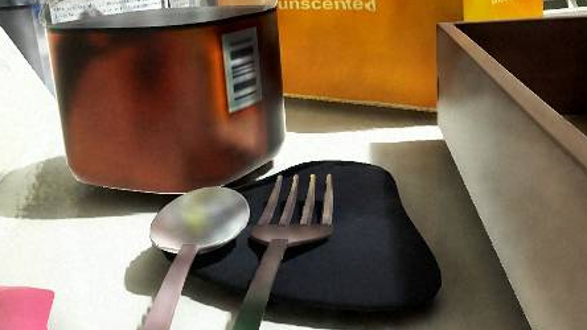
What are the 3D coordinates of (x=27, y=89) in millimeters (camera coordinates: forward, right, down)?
(452, -170, -49)

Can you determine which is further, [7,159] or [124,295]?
[7,159]

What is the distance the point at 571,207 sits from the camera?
12.7 cm

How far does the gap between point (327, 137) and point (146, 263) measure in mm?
158

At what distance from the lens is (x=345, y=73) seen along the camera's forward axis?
0.42m

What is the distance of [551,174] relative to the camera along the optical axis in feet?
0.46

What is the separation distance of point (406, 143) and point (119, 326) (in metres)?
0.19

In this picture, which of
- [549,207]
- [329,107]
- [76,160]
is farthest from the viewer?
[329,107]

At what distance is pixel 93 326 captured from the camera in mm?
193

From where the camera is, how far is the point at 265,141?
0.988 feet

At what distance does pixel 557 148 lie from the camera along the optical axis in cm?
13.4

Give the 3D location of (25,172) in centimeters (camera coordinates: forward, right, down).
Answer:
(34.4, -13.0, 0.3)

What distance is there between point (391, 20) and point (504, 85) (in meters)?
0.21

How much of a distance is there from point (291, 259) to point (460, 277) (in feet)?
0.16

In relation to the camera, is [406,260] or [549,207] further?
[406,260]

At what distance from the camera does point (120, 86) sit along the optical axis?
0.27m

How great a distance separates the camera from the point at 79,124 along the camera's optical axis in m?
0.28
